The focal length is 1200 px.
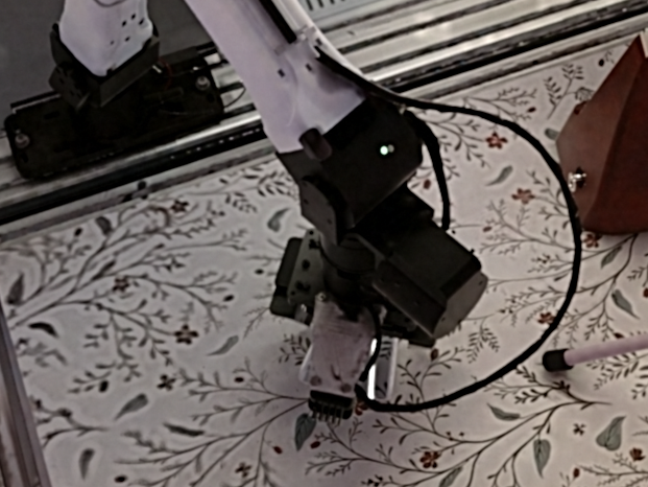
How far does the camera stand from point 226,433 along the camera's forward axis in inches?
38.69

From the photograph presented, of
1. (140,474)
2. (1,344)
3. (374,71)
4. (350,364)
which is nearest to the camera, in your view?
(350,364)

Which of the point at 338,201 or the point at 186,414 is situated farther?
the point at 186,414

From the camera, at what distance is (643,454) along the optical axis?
3.157 ft

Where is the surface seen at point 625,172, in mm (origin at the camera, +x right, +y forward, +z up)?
(250, 999, 58)

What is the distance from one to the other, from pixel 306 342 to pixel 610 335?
258mm

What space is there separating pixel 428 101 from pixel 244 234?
0.338 metres

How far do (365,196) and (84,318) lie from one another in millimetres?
374

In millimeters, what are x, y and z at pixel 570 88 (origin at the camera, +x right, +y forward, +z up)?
(232, 1138, 146)

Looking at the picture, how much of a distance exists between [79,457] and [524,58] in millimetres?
571

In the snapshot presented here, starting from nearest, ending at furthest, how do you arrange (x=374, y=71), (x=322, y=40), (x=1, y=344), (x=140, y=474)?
1. (x=322, y=40)
2. (x=140, y=474)
3. (x=1, y=344)
4. (x=374, y=71)

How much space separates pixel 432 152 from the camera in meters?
0.800

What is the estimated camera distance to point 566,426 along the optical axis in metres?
0.976

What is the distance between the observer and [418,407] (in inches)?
34.74

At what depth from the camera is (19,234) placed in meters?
1.115

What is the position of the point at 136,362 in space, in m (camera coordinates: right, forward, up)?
(-0.160, 1.017, -0.101)

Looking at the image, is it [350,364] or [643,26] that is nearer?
[350,364]

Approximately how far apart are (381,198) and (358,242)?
0.178ft

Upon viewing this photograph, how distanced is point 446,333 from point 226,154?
385mm

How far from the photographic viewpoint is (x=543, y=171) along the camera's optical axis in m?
1.095

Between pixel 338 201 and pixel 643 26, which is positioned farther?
pixel 643 26

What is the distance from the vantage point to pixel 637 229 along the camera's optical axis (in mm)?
1054

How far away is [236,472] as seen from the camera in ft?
3.168
